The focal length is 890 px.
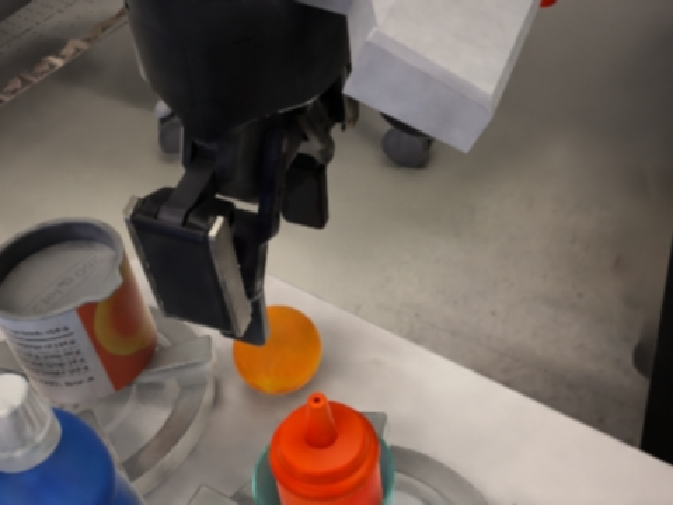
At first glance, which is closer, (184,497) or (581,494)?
(581,494)

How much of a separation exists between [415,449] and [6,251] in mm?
209

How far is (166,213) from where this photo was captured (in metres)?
0.290

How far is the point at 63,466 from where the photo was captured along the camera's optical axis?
0.294 meters

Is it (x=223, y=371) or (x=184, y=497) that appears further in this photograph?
(x=223, y=371)

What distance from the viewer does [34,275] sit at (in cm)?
41.4

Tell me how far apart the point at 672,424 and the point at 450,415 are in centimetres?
35.6

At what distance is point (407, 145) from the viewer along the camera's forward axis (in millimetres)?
1285

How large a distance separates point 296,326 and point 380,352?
2.13 inches

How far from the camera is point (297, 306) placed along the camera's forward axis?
18.88 inches

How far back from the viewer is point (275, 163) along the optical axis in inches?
12.65

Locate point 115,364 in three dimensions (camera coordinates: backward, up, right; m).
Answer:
(-0.407, -0.051, -0.101)

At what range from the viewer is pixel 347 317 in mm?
468

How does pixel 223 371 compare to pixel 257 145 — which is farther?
pixel 223 371

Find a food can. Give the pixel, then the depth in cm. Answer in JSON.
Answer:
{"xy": [65, 352], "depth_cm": 39.1}

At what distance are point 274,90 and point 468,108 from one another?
0.083 m

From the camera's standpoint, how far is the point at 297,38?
0.275 m

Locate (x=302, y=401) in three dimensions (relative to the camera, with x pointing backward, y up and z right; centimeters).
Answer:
(-42.9, -7.2, -1.7)
